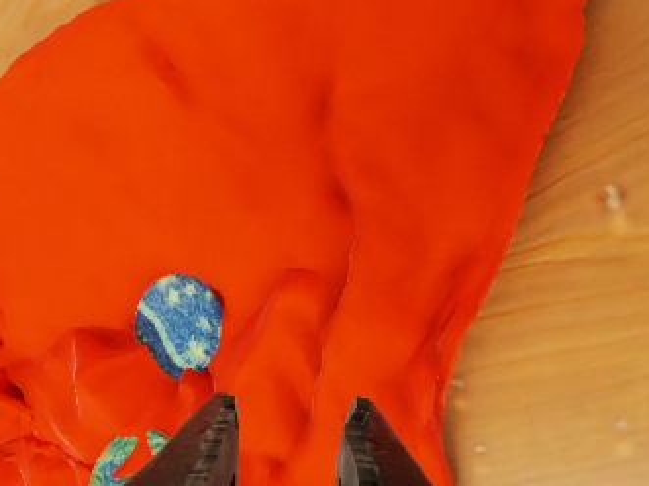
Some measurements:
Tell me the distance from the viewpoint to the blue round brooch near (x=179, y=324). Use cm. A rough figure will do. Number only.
20
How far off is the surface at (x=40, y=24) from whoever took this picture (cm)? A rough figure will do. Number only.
24
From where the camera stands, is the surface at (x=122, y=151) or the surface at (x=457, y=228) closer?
surface at (x=457, y=228)
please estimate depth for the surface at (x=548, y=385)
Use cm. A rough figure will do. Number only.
17
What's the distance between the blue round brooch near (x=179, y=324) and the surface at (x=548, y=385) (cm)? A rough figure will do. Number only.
13
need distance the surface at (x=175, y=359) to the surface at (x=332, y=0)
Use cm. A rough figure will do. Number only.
14
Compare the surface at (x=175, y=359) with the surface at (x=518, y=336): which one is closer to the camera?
surface at (x=518, y=336)
